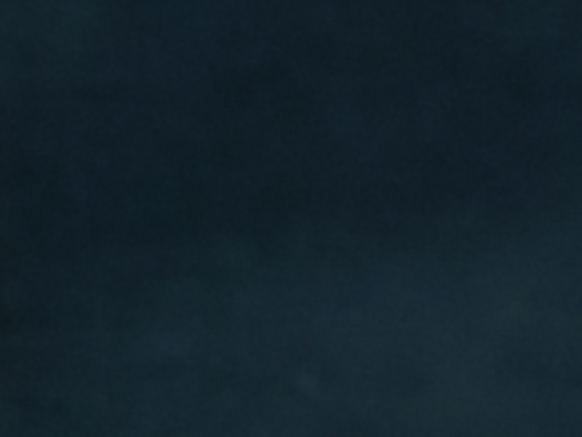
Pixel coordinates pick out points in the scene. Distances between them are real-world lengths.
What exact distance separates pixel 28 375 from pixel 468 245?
141 mm

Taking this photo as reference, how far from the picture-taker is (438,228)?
39.9 cm

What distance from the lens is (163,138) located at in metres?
0.395

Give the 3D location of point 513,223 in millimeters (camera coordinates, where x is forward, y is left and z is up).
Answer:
(397, -65, -2)

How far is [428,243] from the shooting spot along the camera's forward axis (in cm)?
40.1

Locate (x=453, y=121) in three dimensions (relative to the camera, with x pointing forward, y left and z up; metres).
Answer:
(0.387, -0.047, 0.028)

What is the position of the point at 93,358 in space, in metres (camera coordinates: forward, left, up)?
(0.421, 0.060, -0.042)

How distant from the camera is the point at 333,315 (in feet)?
1.348

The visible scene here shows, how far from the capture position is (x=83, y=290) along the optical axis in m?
0.414

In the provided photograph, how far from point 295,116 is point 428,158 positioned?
4.0cm

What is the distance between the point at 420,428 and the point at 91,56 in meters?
0.151

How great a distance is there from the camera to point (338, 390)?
419 mm

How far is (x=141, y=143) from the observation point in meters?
0.396

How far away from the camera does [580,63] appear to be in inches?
14.90

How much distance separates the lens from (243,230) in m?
0.403

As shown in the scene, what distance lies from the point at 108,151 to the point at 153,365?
6.9cm
